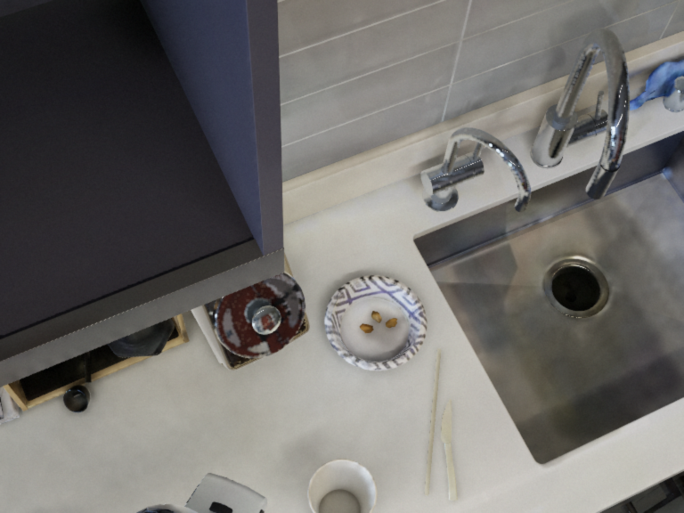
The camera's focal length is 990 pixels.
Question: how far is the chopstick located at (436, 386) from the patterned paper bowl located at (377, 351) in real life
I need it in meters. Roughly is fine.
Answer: Close to 0.1 meters.

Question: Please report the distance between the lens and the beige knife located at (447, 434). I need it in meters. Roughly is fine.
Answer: 1.4 meters from the camera.

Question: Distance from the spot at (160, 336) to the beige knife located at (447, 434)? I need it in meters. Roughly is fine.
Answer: Looks like 0.4 meters.

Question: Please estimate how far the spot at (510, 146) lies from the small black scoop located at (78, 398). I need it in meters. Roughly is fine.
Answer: roughly 0.8 meters

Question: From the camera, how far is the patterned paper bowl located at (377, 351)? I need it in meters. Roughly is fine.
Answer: Approximately 1.5 meters.

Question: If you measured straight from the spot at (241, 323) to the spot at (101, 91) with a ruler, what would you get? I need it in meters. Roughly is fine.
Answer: Close to 0.5 meters.

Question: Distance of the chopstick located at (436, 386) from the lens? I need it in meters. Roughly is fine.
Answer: It's roughly 1.4 meters from the lens.

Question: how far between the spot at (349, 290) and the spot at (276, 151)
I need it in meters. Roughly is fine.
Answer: Somewhere around 0.8 meters.

